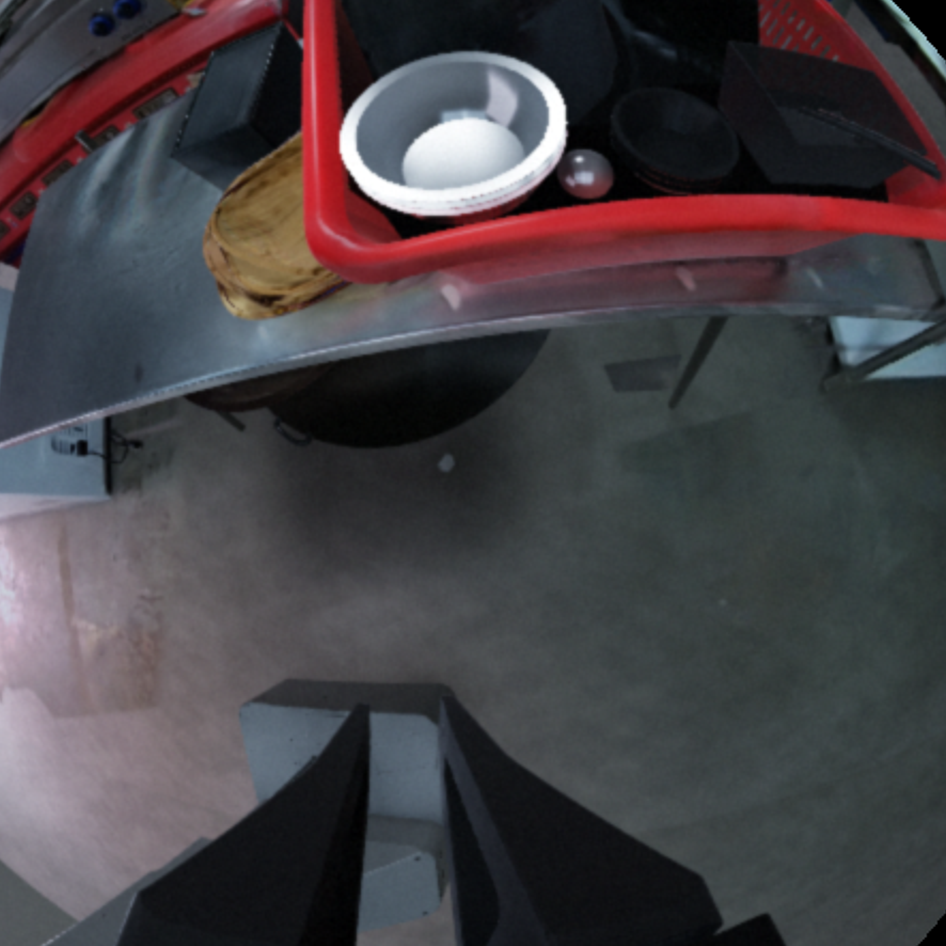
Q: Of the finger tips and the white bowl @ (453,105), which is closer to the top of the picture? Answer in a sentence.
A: The white bowl @ (453,105) is closer to the top edge than the finger tips.
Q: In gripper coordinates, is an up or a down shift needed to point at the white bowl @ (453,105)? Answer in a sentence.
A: The gripper should go up.
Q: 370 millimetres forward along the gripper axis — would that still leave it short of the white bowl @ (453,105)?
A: No
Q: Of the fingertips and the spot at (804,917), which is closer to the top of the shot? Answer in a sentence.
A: The fingertips are closer to the top edge than the spot at (804,917).
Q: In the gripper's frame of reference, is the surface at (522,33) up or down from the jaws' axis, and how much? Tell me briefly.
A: 289 millimetres up in the wrist view.
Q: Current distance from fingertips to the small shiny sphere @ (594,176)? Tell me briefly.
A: Roughly 254 millimetres.
